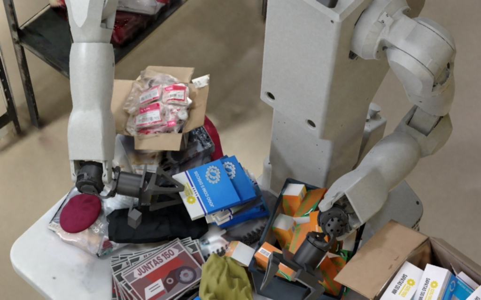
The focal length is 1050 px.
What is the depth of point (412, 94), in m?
2.323
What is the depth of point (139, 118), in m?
2.561
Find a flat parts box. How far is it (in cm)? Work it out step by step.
Pixel: (210, 194)
Opposite edges: (181, 198), (230, 180)
Size in the image = √((230 − 181)² + (198 − 180)²) = 52 px
Physical size ≈ 12.6 cm
Distance = focal length × physical size / size in the image = 1050 × 12.6 / 52 = 254.4 cm
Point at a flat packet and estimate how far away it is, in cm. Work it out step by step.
Pixel: (184, 271)
Opposite edges: (135, 293), (193, 257)
Size in the image = √((193 − 135)² + (293 − 257)²) = 68 px
Physical size ≈ 16.1 cm
Distance = focal length × physical size / size in the image = 1050 × 16.1 / 68 = 248.6 cm
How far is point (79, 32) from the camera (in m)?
2.443
